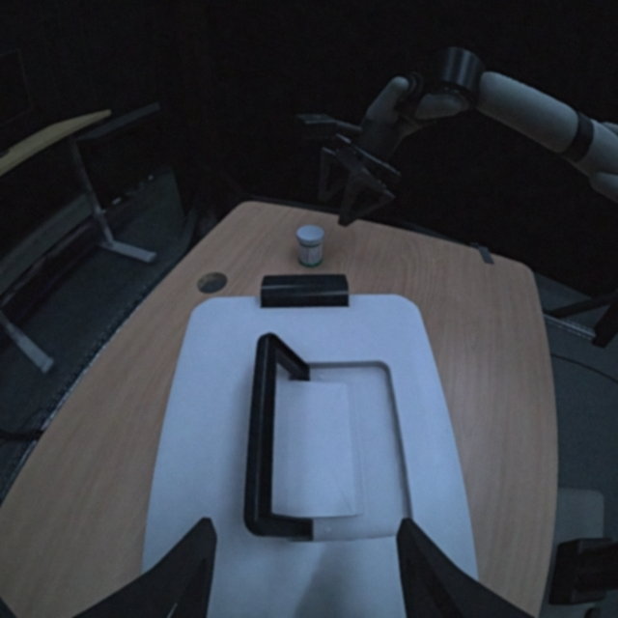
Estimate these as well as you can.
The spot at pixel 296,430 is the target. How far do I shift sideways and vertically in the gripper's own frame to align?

left: 6 millimetres, down: 11 millimetres

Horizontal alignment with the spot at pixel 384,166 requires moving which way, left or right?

right

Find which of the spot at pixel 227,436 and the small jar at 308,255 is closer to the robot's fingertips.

the spot at pixel 227,436

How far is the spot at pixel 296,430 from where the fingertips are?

~77 millimetres

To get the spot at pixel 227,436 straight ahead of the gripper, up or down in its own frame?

down

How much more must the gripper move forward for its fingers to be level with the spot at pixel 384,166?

~329 millimetres

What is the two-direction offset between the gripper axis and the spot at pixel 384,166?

right: 95 millimetres, up: 167 millimetres

